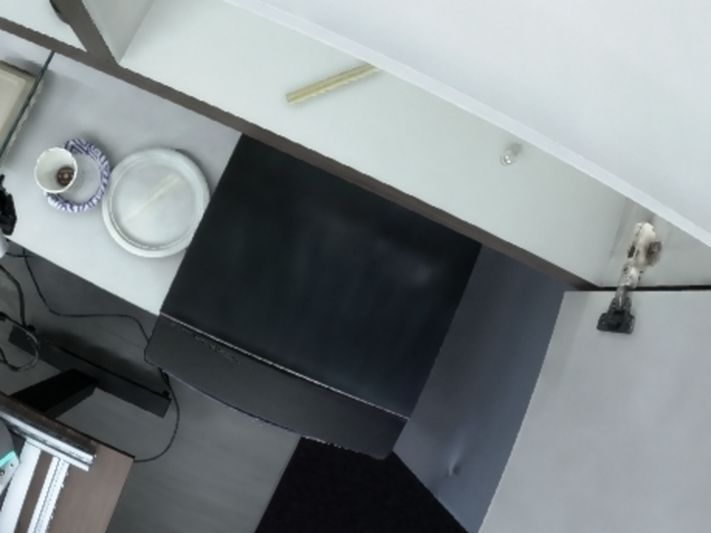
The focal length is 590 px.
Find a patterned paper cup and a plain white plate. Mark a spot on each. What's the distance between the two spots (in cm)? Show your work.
Patterned paper cup: at (44, 169), depth: about 113.3 cm
Plain white plate: at (154, 196), depth: about 122.4 cm
Offset in the image plane: about 22.0 cm
Depth offset = 122.4 - 113.3 = 9.1 cm
Straight-line distance = sqrt(offset in the image plane^2 + depth offset^2) = sqrt(22.0^2 + 9.1^2) = 23.8 cm
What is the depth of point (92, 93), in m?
1.244
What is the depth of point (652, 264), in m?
0.498
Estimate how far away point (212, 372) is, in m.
0.762
